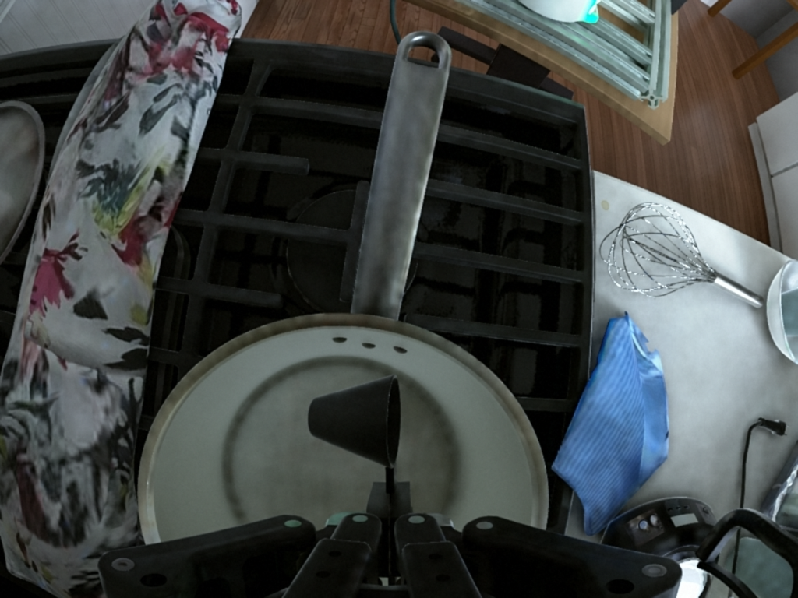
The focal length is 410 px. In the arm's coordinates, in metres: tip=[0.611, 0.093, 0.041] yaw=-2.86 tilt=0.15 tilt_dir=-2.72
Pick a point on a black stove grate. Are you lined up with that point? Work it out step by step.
Black stove grate: at (344, 58)
Spot straight below the gripper: (369, 446)
Error right in the image ≈ -0.025 m
Error up in the image ≈ 0.301 m
Image right, in the arm's axes = (cos(yaw), sin(yaw)) = (cos(-2.86), sin(-2.86)) = (-0.961, -0.278)
Image up, in the arm's axes = (-sin(yaw), cos(yaw)) = (0.278, -0.961)
Move = error right · image right + error up · image up = -0.025 · (-0.961, -0.278) + 0.301 · (0.278, -0.961) = (0.108, -0.282) m
New position = tip + move = (0.611, 0.093) + (0.108, -0.282) = (0.719, -0.189) m
Distance to move = √(0.108² + (-0.282)²) = 0.302 m
Lined up (within 0.02 m)? 0.302 ≥ 0.02, so no
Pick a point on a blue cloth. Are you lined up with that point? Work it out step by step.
Blue cloth: at (602, 455)
Spot straight below the gripper: (369, 446)
Error right in the image ≈ 0.185 m
Error up in the image ≈ -0.026 m
Image right, in the arm's axes = (cos(yaw), sin(yaw)) = (cos(-2.86), sin(-2.86)) = (-0.961, -0.278)
Image up, in the arm's axes = (-sin(yaw), cos(yaw)) = (0.278, -0.961)
Move = error right · image right + error up · image up = 0.185 · (-0.961, -0.278) + (-0.026) · (0.278, -0.961) = (-0.185, -0.026) m
New position = tip + move = (0.611, 0.093) + (-0.185, -0.026) = (0.426, 0.067) m
Distance to move = √((-0.185)² + (-0.026)²) = 0.187 m
Lined up (within 0.02 m)? 0.187 ≥ 0.02, so no
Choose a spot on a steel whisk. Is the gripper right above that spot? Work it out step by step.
Steel whisk: at (719, 282)
Spot straight below the gripper: (369, 446)
Error right in the image ≈ 0.360 m
Error up in the image ≈ 0.122 m
Image right, in the arm's axes = (cos(yaw), sin(yaw)) = (cos(-2.86), sin(-2.86)) = (-0.961, -0.278)
Image up, in the arm's axes = (-sin(yaw), cos(yaw)) = (0.278, -0.961)
Move = error right · image right + error up · image up = 0.360 · (-0.961, -0.278) + 0.122 · (0.278, -0.961) = (-0.312, -0.217) m
New position = tip + move = (0.611, 0.093) + (-0.312, -0.217) = (0.299, -0.124) m
Distance to move = √((-0.312)² + (-0.217)²) = 0.380 m
Lined up (within 0.02 m)? 0.380 ≥ 0.02, so no
